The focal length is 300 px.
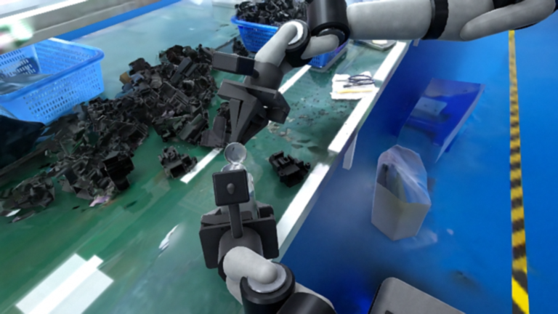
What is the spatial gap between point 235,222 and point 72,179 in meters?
0.384

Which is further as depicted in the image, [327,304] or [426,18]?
[426,18]

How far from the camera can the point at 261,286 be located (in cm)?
29.5

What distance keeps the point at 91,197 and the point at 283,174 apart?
1.208 feet

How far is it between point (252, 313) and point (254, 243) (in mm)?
92

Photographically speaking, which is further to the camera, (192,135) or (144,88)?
(144,88)

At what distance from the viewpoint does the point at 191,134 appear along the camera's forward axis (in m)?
0.681

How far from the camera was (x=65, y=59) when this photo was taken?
0.909 m

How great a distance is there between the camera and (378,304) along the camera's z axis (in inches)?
38.20

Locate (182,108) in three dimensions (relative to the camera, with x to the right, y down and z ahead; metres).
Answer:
(-0.232, -0.115, 0.712)

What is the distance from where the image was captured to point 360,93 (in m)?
0.852

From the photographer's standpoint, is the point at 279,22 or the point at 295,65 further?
the point at 279,22

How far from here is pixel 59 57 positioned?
3.014ft

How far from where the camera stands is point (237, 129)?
447 mm

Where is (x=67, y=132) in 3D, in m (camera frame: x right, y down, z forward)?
(-0.456, -0.052, 0.641)

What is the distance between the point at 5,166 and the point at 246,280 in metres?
0.676

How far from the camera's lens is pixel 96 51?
83.2cm
